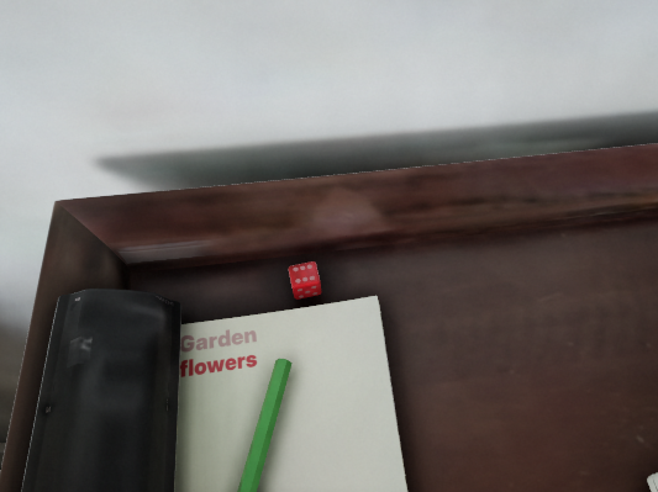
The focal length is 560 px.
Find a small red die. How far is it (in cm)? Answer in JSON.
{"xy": [309, 274], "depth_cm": 28.4}
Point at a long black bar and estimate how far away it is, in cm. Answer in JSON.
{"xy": [84, 416], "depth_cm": 21.6}
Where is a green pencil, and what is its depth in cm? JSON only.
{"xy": [277, 379], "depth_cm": 25.5}
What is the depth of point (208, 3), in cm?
24.9
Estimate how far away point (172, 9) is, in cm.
24.9
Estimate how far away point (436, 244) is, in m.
0.32
